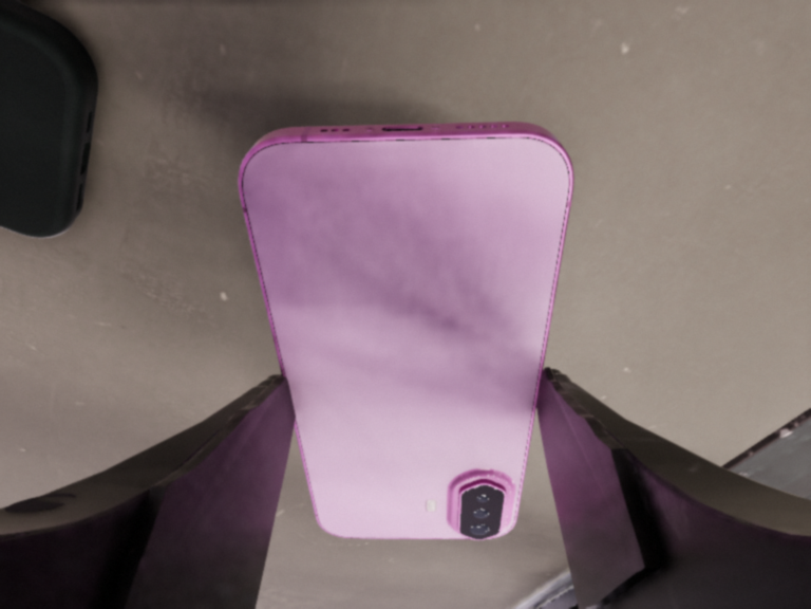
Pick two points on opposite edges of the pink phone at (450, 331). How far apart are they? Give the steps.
True size: about 7.1 cm
Edge pixels: (272, 336), (550, 329)
Size in the image = sqrt((550 - 272)^2 + (336 - 329)^2) = 278 px
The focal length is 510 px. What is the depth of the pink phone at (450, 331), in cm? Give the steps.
Depth = focal length * true size / size in the image = 510 * 7.1 / 278 = 13.0 cm
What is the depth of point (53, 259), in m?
0.202
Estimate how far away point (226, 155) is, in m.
0.172
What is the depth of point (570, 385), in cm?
12.6
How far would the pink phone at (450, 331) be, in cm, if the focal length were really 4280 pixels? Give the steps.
Depth = focal length * true size / size in the image = 4280 * 7.1 / 278 = 109.3 cm
